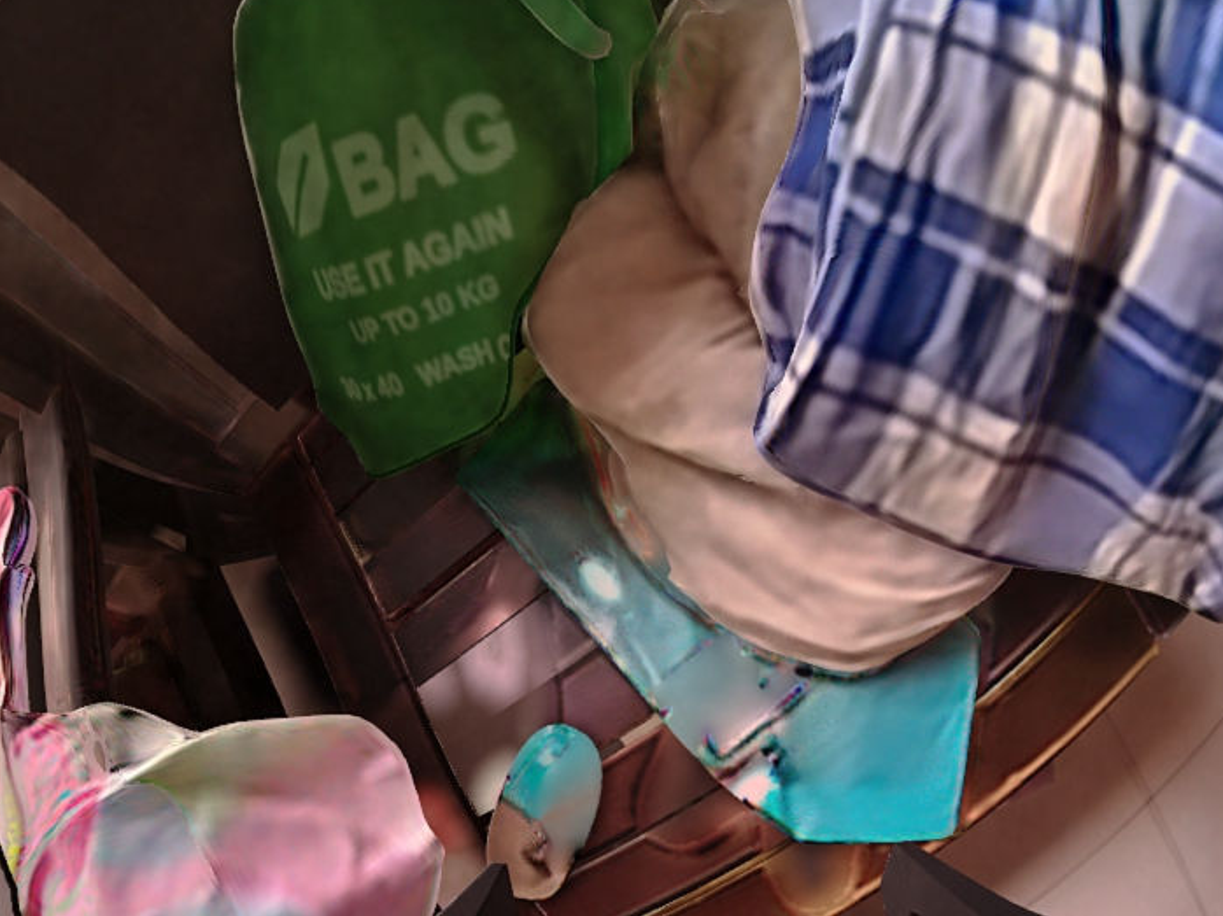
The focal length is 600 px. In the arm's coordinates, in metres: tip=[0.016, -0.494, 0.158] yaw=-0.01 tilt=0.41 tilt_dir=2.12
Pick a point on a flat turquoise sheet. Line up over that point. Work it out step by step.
Flat turquoise sheet: pixel (869, 780)
Spot straight below the gripper: (755, 675)
Error right in the image ≈ 0.066 m
Error up in the image ≈ -0.062 m
Image right, in the arm's axes = (cos(yaw), sin(yaw)) = (cos(-0.01), sin(-0.01)) = (1.000, -0.010)
Image up, in the arm's axes = (-sin(yaw), cos(yaw)) = (0.010, 1.000)
Move = error right * image right + error up * image up = 0.066 * (1.000, -0.010) + (-0.062) * (0.010, 1.000) = (0.065, -0.063) m
Goal = tip + move = (0.016, -0.494) + (0.065, -0.063) = (0.081, -0.557) m
Length of the move = sqrt(0.065^2 + (-0.063)^2) = 0.091 m
Already lined up (within 0.02 m)? 0.091 >= 0.02, so no
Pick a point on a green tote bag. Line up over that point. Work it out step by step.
Green tote bag: pixel (473, 109)
Spot straight below the gripper: (755, 675)
Error right in the image ≈ -0.126 m
Error up in the image ≈ 0.287 m
Image right, in the arm's axes = (cos(yaw), sin(yaw)) = (cos(-0.01), sin(-0.01)) = (1.000, -0.010)
Image up, in the arm's axes = (-sin(yaw), cos(yaw)) = (0.010, 1.000)
Move = error right * image right + error up * image up = -0.126 * (1.000, -0.010) + 0.287 * (0.010, 1.000) = (-0.123, 0.288) m
Goal = tip + move = (0.016, -0.494) + (-0.123, 0.288) = (-0.107, -0.206) m
Length of the move = sqrt((-0.123)^2 + 0.288^2) = 0.313 m
Already lined up (within 0.02 m)? 0.313 >= 0.02, so no
